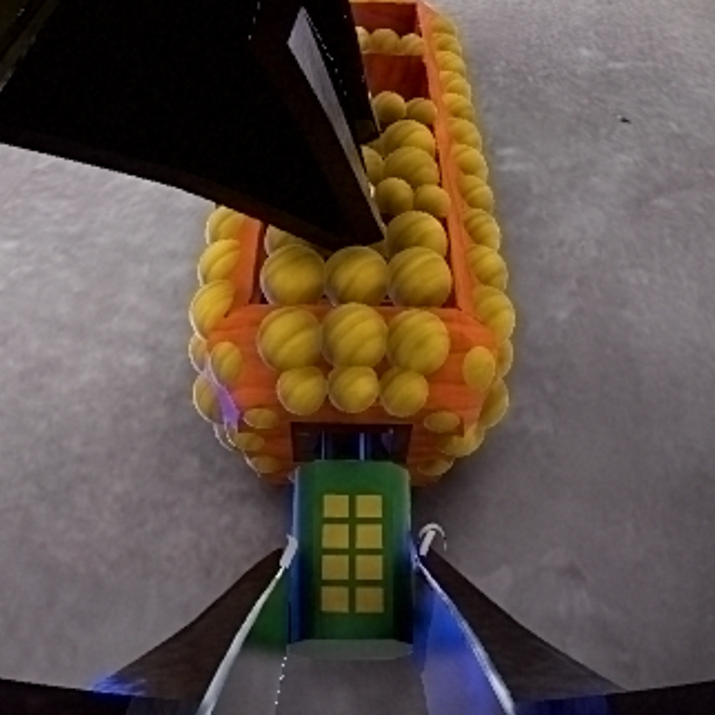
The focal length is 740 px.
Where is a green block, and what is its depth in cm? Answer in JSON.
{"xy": [351, 549], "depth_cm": 12.8}
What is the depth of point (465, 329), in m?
0.141
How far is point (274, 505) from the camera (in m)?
0.170
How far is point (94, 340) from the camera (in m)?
0.200
